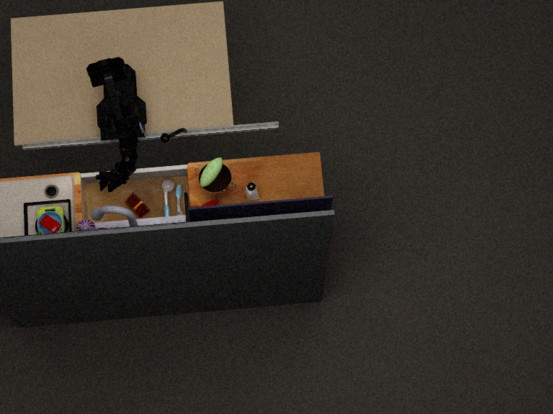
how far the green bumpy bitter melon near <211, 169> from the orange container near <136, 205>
Best guess: 0.27 m.
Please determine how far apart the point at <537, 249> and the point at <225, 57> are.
1.40 m or so.
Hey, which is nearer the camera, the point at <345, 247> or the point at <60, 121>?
It looks like the point at <60, 121> is nearer.
